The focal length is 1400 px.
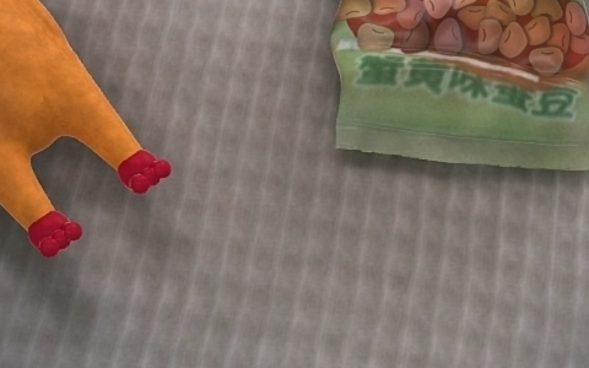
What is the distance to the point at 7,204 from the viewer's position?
393mm

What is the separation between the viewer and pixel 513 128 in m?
0.416

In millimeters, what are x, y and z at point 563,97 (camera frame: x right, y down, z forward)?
(80, -26, 411)

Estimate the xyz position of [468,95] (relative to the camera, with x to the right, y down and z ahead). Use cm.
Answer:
(5.1, -2.6, 41.2)

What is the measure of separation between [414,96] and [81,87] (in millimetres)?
97

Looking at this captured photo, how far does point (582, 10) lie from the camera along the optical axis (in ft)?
1.386

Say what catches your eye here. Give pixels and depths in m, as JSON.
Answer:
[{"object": "green snack bag", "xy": [485, 77], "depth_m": 0.411}]

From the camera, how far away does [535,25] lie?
417 millimetres

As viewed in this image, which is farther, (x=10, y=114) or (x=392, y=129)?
(x=392, y=129)

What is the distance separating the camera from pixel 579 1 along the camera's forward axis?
16.64 inches

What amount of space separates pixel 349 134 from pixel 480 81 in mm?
43

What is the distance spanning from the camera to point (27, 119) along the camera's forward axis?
398 millimetres

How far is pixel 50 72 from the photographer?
0.402 m

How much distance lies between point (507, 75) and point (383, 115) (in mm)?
39

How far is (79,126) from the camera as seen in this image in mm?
403

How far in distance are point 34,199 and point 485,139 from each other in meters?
0.133
